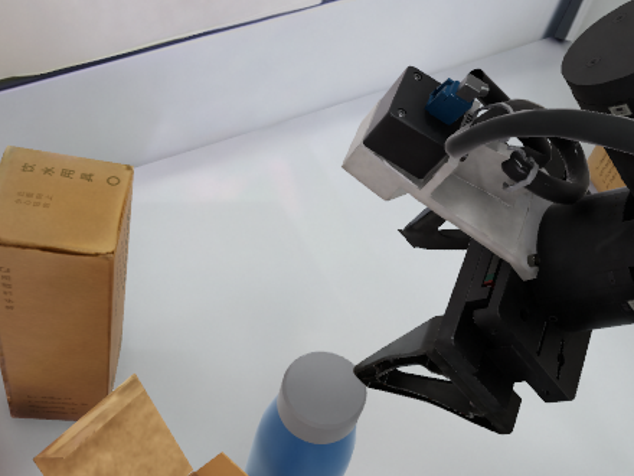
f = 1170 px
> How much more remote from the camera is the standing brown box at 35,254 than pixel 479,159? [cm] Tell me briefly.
The standing brown box at 35,254 is 14.1 cm farther back.
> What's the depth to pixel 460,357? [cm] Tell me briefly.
About 47.2 cm from the camera.
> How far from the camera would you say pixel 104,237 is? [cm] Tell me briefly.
I'd say 61.0 cm.
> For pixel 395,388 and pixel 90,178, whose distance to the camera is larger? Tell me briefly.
I think pixel 90,178.
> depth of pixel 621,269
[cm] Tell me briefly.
Somewhere near 45.7 cm.
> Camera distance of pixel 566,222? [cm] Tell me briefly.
I'd say 47.8 cm.
